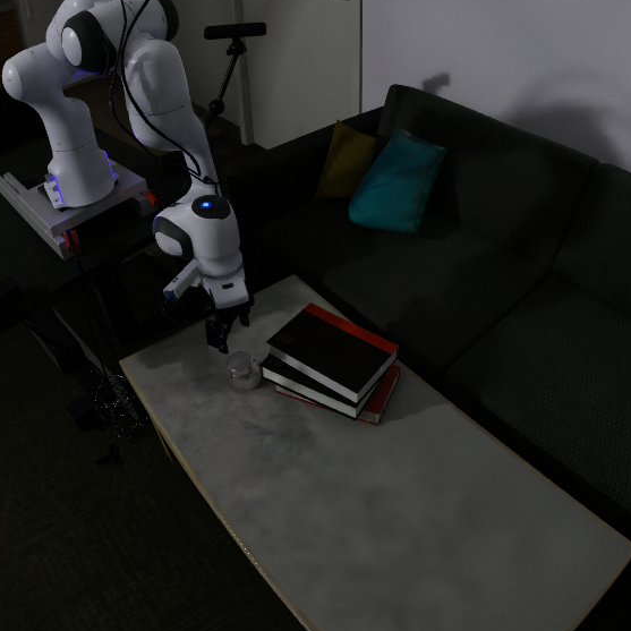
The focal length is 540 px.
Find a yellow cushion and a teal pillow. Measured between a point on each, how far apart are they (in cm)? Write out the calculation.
Yellow cushion: pixel (347, 158), depth: about 177.7 cm
Teal pillow: pixel (403, 184), depth: about 163.9 cm
Gap in the image plane: about 19.9 cm
Depth gap = 177.7 - 163.9 = 13.8 cm
Distance = sqrt(gap in the image plane^2 + depth gap^2) = sqrt(19.9^2 + 13.8^2) = 24.2 cm
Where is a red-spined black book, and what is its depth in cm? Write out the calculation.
Location: (299, 348)
Edges: (286, 324), (381, 378)
Size in the image = sqrt((381 - 286)^2 + (378 - 324)^2) = 109 px
Actual size: about 24.4 cm
Distance from the camera = focal length * actual size / size in the image = 540 * 24.4 / 109 = 120.9 cm
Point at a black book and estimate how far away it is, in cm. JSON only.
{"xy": [327, 400], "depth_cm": 109.0}
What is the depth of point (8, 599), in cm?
104.9
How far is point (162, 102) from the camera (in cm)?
80.9
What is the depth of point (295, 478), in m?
1.000
